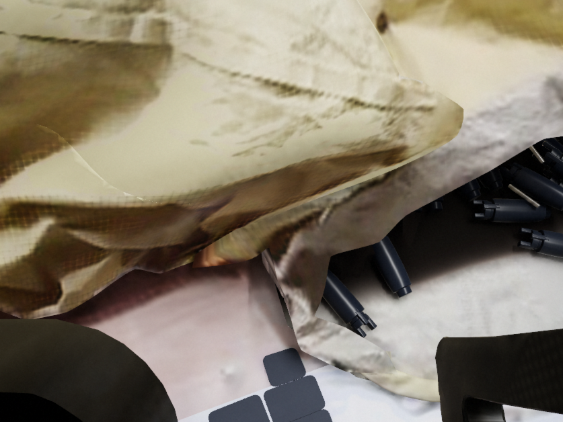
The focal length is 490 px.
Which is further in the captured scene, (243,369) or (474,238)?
(474,238)

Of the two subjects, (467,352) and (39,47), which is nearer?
(467,352)

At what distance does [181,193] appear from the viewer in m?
0.246

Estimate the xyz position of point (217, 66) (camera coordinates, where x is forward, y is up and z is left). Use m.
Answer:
(0.204, 0.060, 0.027)

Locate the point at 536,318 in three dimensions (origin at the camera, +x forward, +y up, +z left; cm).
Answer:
(35.8, -7.9, -18.7)

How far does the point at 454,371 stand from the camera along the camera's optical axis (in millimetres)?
88

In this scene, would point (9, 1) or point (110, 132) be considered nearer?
point (9, 1)

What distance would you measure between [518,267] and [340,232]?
0.154m

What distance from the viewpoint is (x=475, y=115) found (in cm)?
30.3

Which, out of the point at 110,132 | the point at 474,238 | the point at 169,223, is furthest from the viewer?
the point at 474,238

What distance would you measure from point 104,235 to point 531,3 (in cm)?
29.6

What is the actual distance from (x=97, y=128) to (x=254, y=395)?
210mm

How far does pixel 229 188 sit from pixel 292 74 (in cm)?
7.0

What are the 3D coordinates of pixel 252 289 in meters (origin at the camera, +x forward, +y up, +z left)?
(0.372, -0.061, 0.022)

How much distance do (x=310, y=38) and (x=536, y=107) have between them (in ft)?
0.542

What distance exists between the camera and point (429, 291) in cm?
36.5

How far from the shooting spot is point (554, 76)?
28.8cm

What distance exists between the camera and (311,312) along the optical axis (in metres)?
0.319

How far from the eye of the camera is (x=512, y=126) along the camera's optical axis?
29.9 cm

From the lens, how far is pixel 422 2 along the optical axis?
0.314m

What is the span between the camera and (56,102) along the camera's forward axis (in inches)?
9.85

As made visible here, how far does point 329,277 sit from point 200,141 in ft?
0.560

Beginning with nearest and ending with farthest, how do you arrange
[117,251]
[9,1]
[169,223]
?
[9,1], [169,223], [117,251]
